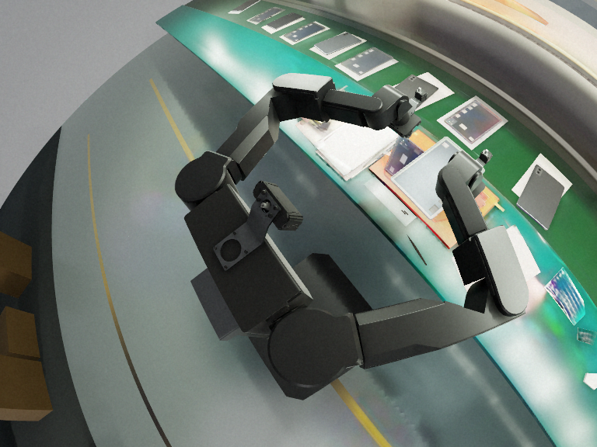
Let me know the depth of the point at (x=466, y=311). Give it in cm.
38.8 cm
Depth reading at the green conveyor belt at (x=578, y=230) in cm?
71.1 cm
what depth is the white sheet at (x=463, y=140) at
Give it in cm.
99.4 cm
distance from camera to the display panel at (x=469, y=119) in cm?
102.4 cm
